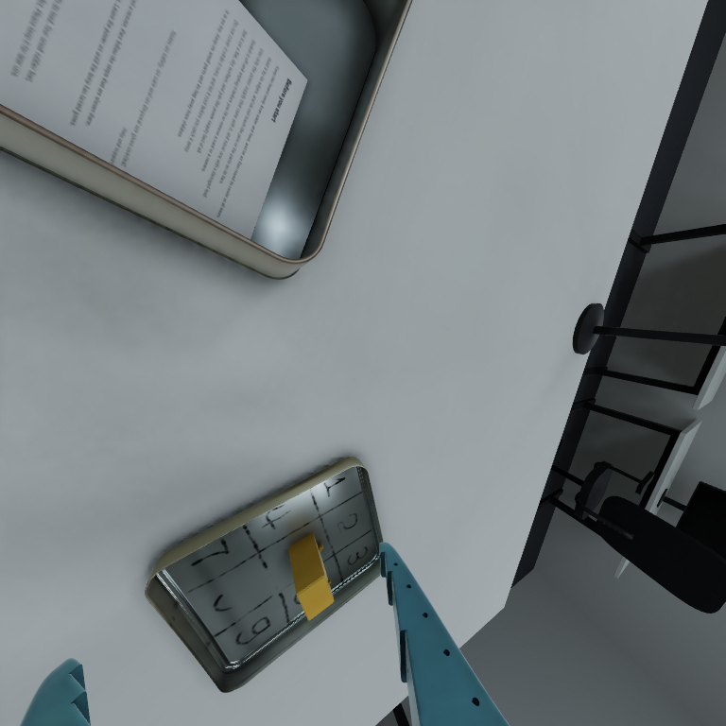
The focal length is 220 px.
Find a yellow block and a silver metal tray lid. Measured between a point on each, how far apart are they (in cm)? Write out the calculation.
Yellow block: at (318, 597), depth: about 18.3 cm
Silver metal tray lid: at (216, 591), depth: about 18.3 cm
Difference in the image plane: about 8.5 cm
Depth difference = 18.3 - 18.3 = 0.0 cm
Total distance = sqrt(difference in the image plane^2 + depth difference^2) = sqrt(8.5^2 + 0.0^2) = 8.5 cm
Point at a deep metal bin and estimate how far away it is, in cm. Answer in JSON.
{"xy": [338, 107], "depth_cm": 13.8}
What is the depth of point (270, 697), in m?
0.249
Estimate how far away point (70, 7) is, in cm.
8.7
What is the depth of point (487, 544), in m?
0.424
